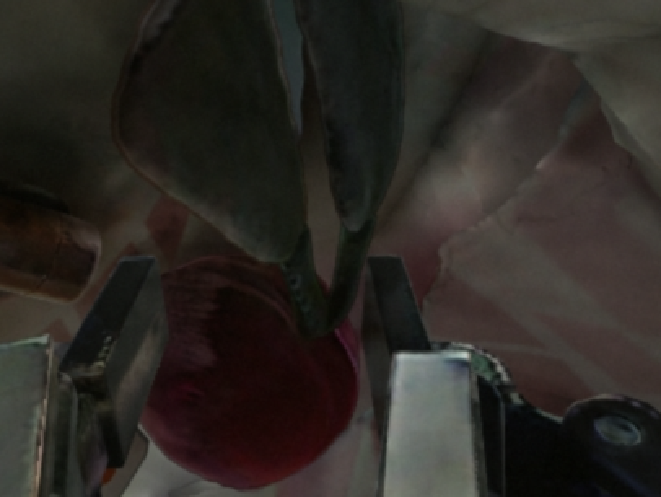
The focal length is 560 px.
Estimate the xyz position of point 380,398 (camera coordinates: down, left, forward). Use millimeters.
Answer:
(26, -9, 98)

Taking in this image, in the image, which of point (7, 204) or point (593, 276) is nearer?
point (593, 276)

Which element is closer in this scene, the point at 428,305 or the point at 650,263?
the point at 650,263

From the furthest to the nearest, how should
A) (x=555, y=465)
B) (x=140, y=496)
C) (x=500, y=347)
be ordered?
1. (x=140, y=496)
2. (x=500, y=347)
3. (x=555, y=465)

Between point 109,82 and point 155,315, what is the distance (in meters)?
0.070

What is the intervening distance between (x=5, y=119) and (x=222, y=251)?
0.085 m

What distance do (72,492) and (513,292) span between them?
0.290 ft

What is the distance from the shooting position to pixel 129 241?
0.589ft

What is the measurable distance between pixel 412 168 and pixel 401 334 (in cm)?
14.4

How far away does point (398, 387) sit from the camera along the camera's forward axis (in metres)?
0.067

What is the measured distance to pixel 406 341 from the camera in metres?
0.090

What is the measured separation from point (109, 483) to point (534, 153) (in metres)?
0.179

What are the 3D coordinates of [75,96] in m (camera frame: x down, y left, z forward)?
(-0.040, 0.067, 0.142)

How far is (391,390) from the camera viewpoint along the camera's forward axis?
0.067 m

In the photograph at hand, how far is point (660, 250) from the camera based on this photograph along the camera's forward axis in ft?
0.311

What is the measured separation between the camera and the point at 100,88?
14.4 cm

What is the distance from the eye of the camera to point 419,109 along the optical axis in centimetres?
20.7

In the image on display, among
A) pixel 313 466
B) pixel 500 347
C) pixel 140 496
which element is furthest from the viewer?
pixel 140 496

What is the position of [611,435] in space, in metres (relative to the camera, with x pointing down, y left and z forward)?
(0.023, -0.035, 0.071)

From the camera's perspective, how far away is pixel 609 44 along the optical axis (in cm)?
6.9

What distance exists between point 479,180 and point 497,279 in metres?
0.096

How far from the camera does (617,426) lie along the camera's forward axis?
0.072 metres

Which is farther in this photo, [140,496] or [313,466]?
[140,496]
